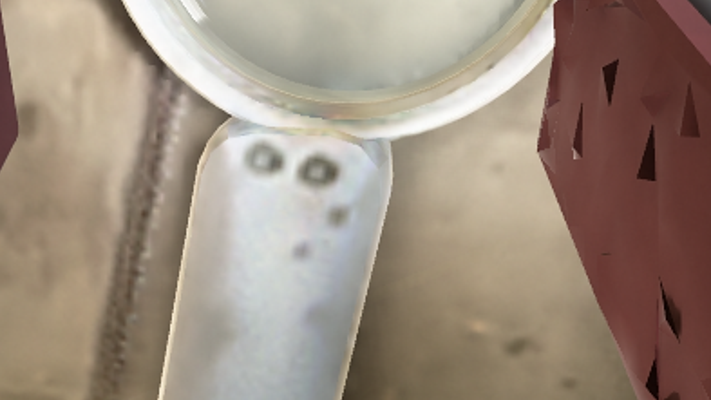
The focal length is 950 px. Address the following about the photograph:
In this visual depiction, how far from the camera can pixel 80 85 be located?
15.7 centimetres

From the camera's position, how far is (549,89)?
0.259 ft

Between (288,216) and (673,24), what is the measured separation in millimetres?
91

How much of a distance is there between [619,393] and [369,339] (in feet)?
0.141

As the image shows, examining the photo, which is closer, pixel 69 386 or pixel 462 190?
pixel 462 190

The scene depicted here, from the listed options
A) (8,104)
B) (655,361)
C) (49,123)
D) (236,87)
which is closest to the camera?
(655,361)

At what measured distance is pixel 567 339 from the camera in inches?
6.35

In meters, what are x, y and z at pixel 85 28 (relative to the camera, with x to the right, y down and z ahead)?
(-0.045, -0.028, 0.154)

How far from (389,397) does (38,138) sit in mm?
76

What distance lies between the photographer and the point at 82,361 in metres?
0.174

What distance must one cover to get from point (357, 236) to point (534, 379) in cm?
4.6

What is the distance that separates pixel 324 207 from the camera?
0.140 metres

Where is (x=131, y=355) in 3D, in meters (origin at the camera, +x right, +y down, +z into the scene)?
(-0.041, 0.029, 0.172)

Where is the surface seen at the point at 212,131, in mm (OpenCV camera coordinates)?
(-24, -11, 157)

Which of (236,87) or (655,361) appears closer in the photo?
(655,361)

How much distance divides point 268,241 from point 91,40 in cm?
4.6

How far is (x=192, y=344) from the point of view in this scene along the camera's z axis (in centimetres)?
15.0

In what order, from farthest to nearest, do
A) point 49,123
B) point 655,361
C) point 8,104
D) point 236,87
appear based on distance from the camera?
point 49,123 > point 236,87 > point 8,104 > point 655,361

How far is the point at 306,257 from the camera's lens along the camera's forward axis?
0.468ft

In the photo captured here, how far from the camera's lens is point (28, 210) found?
16.5cm

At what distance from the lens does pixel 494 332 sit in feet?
0.533

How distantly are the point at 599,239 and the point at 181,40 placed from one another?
0.088 m

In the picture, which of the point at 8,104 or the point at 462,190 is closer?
the point at 8,104
